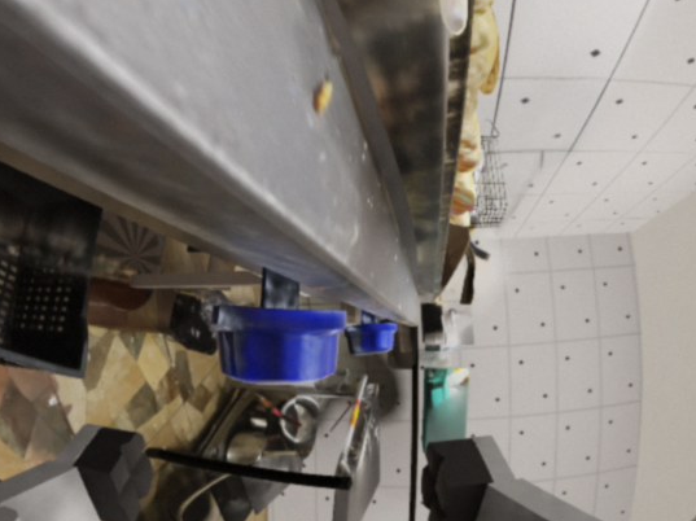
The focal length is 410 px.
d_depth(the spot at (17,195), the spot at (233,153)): 61 cm
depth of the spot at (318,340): 12 cm
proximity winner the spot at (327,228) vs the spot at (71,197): The spot at (327,228)
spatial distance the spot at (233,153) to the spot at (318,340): 9 cm
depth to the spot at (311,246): 8 cm
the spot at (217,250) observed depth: 31 cm
